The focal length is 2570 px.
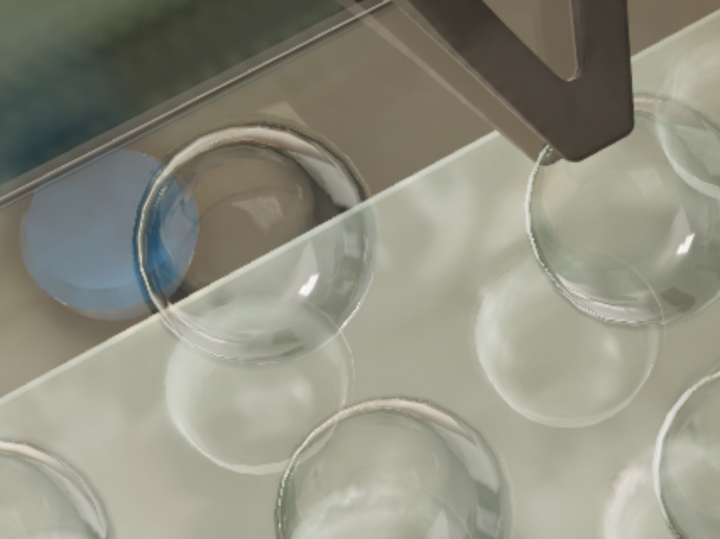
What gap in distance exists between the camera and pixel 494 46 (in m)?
0.481

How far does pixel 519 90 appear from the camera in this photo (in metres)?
0.484

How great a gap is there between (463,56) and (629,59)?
0.109ft

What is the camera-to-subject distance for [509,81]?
0.483 metres

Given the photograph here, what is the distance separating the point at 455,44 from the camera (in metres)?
0.479

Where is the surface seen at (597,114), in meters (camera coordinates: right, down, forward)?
(0.045, -0.030, 0.489)

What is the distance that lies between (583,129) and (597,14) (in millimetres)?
22

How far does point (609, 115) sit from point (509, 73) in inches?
0.87

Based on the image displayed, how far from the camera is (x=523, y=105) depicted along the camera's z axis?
485mm

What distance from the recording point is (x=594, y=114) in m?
0.489

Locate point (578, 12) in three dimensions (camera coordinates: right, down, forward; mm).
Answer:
(41, -49, 486)

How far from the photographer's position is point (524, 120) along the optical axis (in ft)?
1.602

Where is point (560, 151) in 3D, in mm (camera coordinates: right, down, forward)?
(38, -23, 489)

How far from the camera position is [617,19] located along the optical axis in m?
0.487

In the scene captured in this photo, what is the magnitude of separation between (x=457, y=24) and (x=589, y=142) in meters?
0.035

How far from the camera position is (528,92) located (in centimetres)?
48.4
